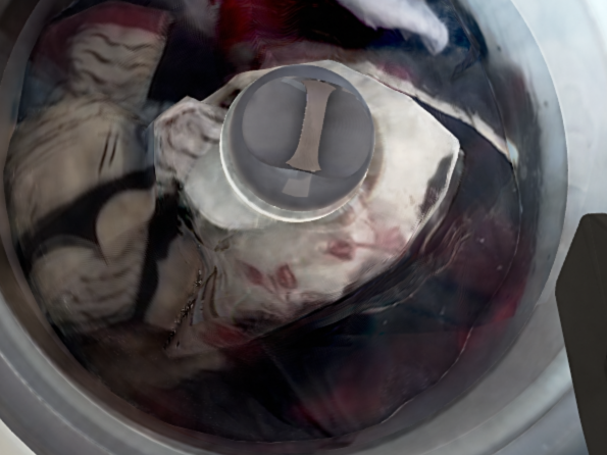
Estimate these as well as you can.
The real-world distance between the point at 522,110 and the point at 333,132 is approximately 26.3 centimeters.
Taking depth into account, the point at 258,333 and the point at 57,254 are 18.7 centimeters apart.
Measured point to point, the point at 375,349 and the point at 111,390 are 24.2 centimeters apart.
